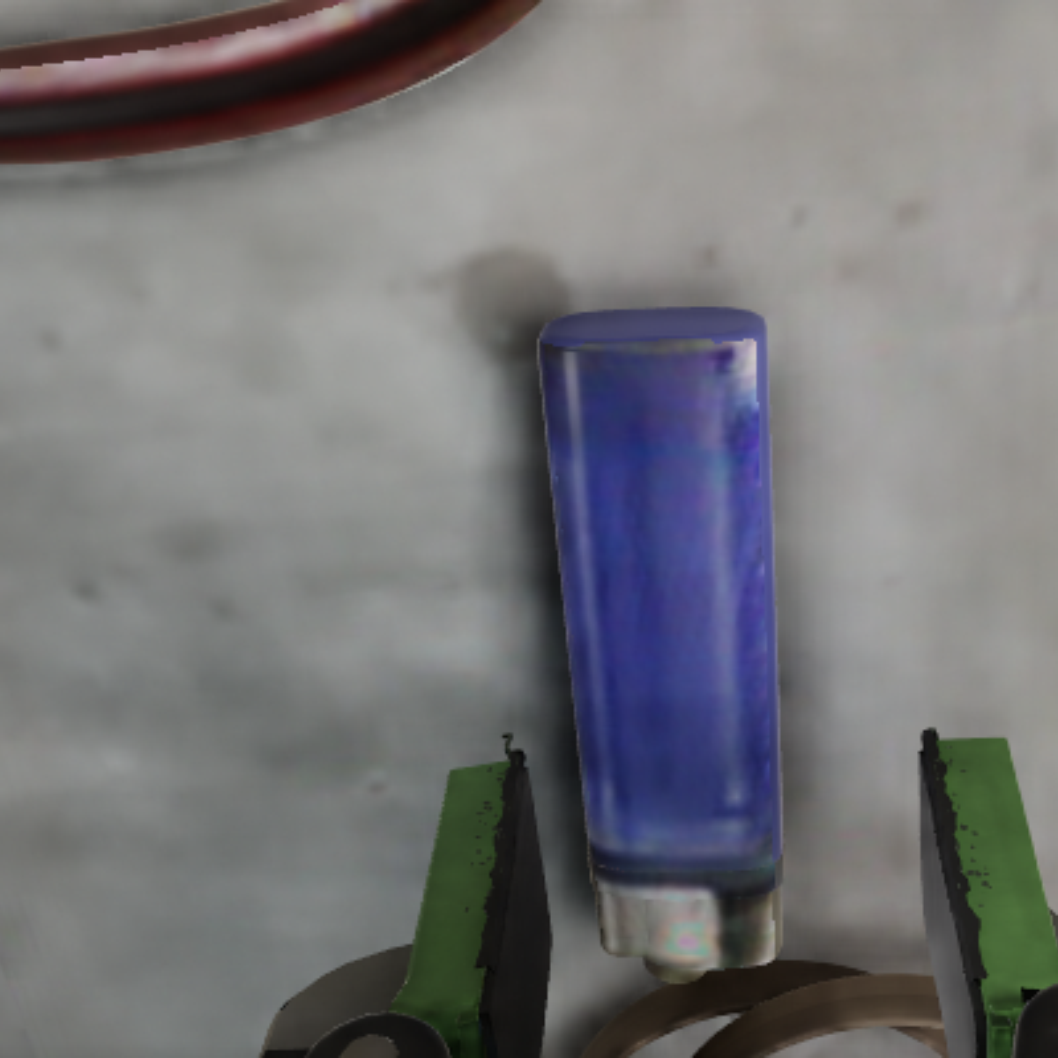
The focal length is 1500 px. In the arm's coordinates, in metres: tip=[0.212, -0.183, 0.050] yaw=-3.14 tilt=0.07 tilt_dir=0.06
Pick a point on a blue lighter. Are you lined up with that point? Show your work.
Blue lighter: pixel (712, 897)
Going straight down, the gripper lands at: (737, 755)
Error right in the picture: about -0.004 m
Error up in the picture: about -0.020 m
Picture right, in the arm's axes = (cos(yaw), sin(yaw)) = (cos(-3.14), sin(-3.14)) = (-1.000, -0.002)
Picture up, in the arm's axes = (-sin(yaw), cos(yaw)) = (0.002, -1.000)
Move = error right * picture right + error up * picture up = -0.004 * (-1.000, -0.002) + (-0.020) * (0.002, -1.000) = (0.004, 0.020) m
New position = tip + move = (0.212, -0.183) + (0.004, 0.020) = (0.216, -0.163) m
Distance to move = sqrt(0.004^2 + 0.020^2) = 0.02040 m
Lined up (within 0.02 m)? 0.02040 >= 0.02, so no
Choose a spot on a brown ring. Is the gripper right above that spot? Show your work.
Brown ring: pixel (763, 1024)
Going straight down, the gripper lands at: (737, 755)
Error right in the picture: about 0.002 m
Error up in the picture: about -0.040 m
Picture right, in the arm's axes = (cos(yaw), sin(yaw)) = (cos(-3.14), sin(-3.14)) = (-1.000, -0.002)
Picture up, in the arm's axes = (-sin(yaw), cos(yaw)) = (0.002, -1.000)
Move = error right * picture right + error up * picture up = 0.002 * (-1.000, -0.002) + (-0.040) * (0.002, -1.000) = (-0.002, 0.040) m
New position = tip + move = (0.212, -0.183) + (-0.002, 0.040) = (0.210, -0.143) m
Distance to move = sqrt((-0.002)^2 + 0.040^2) = 0.040 m
Lined up (within 0.02 m)? 0.040 >= 0.02, so no
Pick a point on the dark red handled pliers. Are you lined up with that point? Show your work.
Dark red handled pliers: pixel (3, 99)
Going straight down, the gripper lands at: (737, 755)
Error right in the picture: about -0.065 m
Error up in the picture: about 0.077 m
Picture right, in the arm's axes = (cos(yaw), sin(yaw)) = (cos(-3.14), sin(-3.14)) = (-1.000, -0.002)
Picture up, in the arm's axes = (-sin(yaw), cos(yaw)) = (0.002, -1.000)
Move = error right * picture right + error up * picture up = -0.065 * (-1.000, -0.002) + 0.077 * (0.002, -1.000) = (0.065, -0.077) m
New position = tip + move = (0.212, -0.183) + (0.065, -0.077) = (0.277, -0.260) m
Distance to move = sqrt(0.065^2 + (-0.077)^2) = 0.101 m
Lined up (within 0.02 m)? 0.101 >= 0.02, so no
